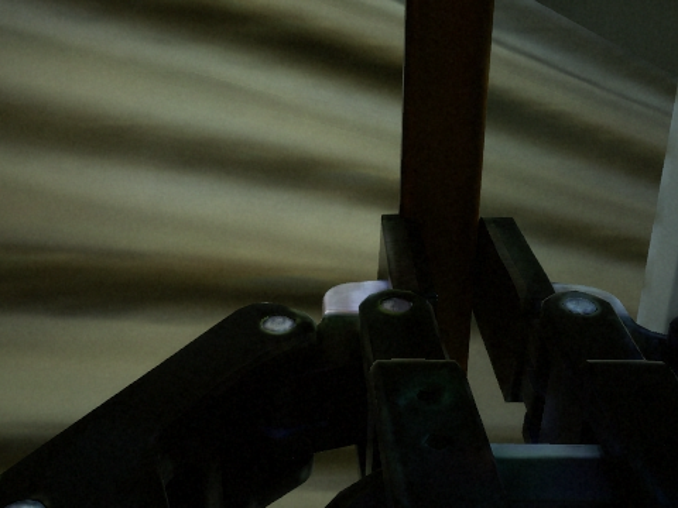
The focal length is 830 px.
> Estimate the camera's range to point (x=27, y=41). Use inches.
approximately 17.7 in
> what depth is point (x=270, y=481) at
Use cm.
approximately 12.5 cm
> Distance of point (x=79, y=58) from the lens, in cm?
approximately 45.5 cm
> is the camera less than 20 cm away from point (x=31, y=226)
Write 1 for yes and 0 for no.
0
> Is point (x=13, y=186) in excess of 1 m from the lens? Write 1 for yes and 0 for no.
0
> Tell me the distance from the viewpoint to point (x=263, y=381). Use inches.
approximately 4.6 in
